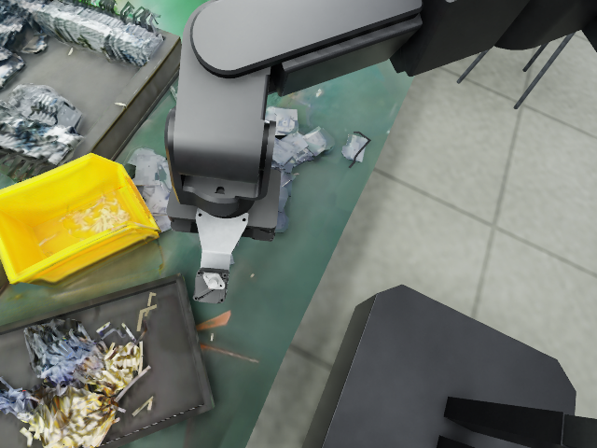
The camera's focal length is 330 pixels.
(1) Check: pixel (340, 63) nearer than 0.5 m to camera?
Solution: Yep.
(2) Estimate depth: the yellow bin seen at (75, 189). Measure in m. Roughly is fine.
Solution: 0.40 m.
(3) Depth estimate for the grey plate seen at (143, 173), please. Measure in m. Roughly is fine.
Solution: 0.45 m.
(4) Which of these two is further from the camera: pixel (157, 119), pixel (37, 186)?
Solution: Pixel (157, 119).
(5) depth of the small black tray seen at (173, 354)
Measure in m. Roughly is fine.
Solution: 0.37 m.
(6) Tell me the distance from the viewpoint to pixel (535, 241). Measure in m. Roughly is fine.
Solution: 1.39 m.
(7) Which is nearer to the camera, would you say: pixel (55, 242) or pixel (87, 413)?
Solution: Pixel (87, 413).
